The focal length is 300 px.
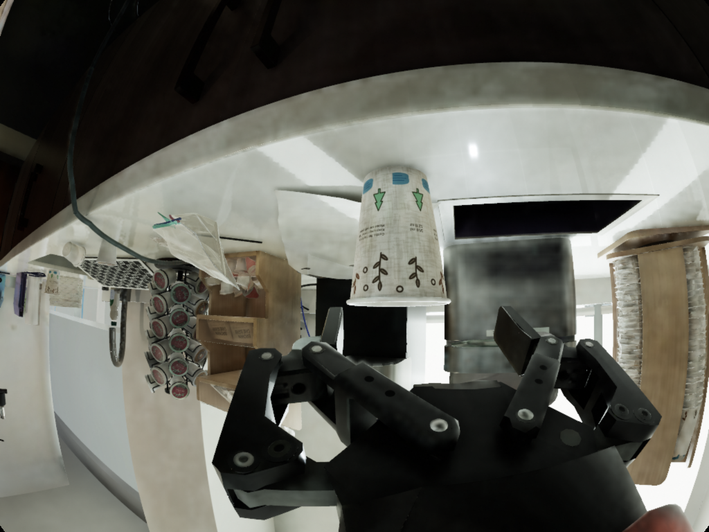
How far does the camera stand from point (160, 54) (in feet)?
1.191

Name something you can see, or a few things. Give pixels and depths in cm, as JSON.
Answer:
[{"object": "cable", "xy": [80, 102], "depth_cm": 27.9}, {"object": "cup", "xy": [412, 237], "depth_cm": 22.7}, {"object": "clear zip bag", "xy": [194, 239], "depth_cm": 28.7}]

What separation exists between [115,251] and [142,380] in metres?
0.925

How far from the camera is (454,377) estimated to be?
57.4 cm

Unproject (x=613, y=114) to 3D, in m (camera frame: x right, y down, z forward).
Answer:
(0.176, -0.103, 0.134)

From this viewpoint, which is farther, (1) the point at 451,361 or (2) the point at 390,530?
(1) the point at 451,361

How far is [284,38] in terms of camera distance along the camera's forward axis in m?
0.246

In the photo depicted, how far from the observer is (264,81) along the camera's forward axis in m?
0.239

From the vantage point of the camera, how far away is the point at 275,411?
106 mm

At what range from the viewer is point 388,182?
0.242m

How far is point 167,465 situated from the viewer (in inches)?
37.46

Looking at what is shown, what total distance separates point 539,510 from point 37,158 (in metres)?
1.717

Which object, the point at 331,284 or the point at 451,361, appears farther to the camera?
the point at 331,284

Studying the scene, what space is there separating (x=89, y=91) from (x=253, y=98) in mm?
845

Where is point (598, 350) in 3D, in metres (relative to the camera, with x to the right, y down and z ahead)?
(0.105, 0.036, 0.097)

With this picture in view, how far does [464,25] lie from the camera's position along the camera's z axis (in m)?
0.183

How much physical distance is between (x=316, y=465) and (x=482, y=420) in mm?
50

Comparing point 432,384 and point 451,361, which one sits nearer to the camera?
point 432,384
